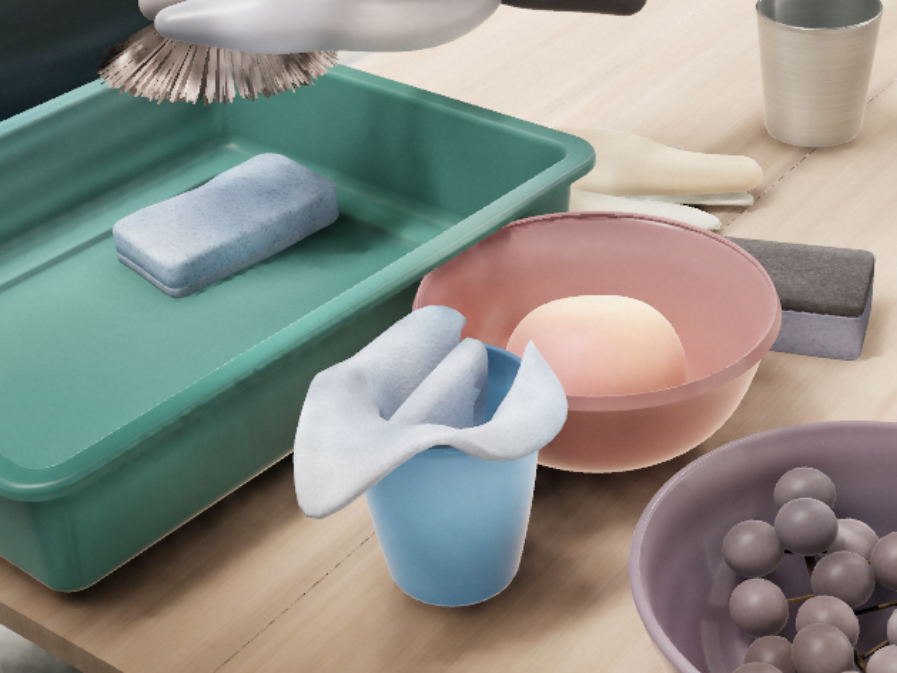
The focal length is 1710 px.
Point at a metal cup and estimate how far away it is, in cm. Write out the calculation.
Position in the image: (812, 93)
Edge pixels: (760, 64), (872, 64)
Apparent size = 872 − 760 = 112 px
Actual size ≈ 5.8 cm
Distance = focal length × actual size / apparent size = 1710 × 5.8 / 112 = 88.6 cm
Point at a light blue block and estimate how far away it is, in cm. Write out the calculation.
Position in the image: (164, 255)
Edge pixels: (130, 268), (326, 178)
Apparent size = √((326 − 130)² + (268 − 178)²) = 216 px
Actual size ≈ 11.3 cm
Distance = focal length × actual size / apparent size = 1710 × 11.3 / 216 = 89.5 cm
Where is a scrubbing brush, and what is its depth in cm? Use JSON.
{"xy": [275, 39], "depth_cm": 79.2}
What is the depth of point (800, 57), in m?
0.902
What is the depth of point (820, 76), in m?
0.905
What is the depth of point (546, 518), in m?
0.676
